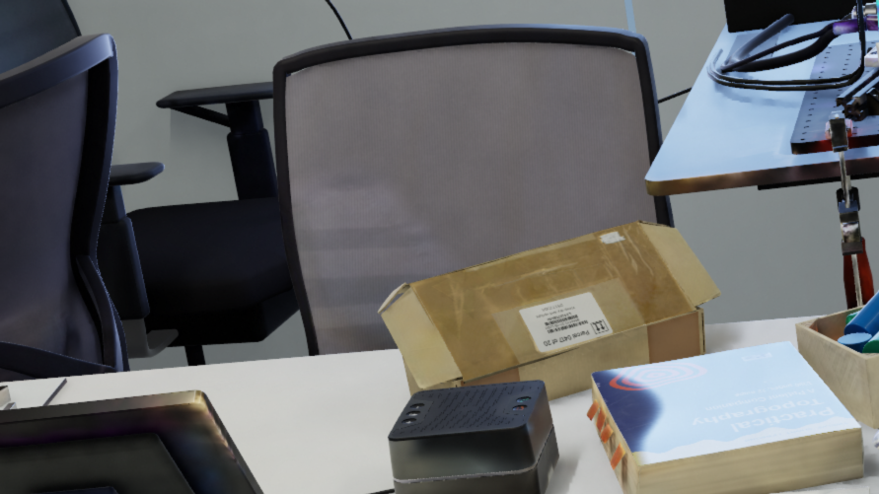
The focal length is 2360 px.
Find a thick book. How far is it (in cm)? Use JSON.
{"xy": [659, 435], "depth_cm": 191.2}
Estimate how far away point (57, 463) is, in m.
1.775
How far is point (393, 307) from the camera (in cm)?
218.4
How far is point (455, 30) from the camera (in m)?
2.625
